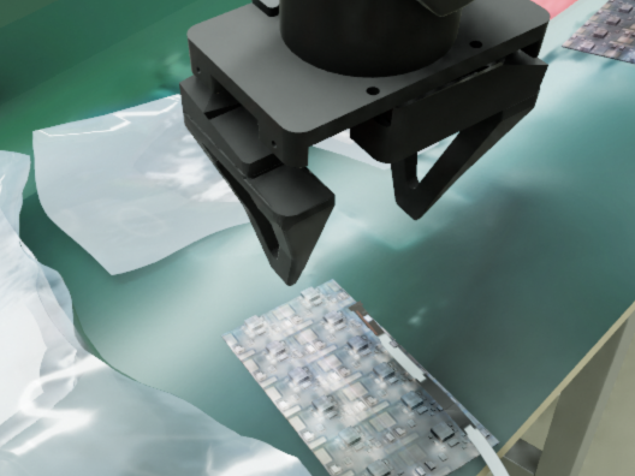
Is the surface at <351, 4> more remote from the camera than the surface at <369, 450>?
nope
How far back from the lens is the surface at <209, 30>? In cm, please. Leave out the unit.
25.1
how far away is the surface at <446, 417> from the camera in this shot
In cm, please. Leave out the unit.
34.5
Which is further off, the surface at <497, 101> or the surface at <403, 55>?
surface at <497, 101>
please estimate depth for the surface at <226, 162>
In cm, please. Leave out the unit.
25.2
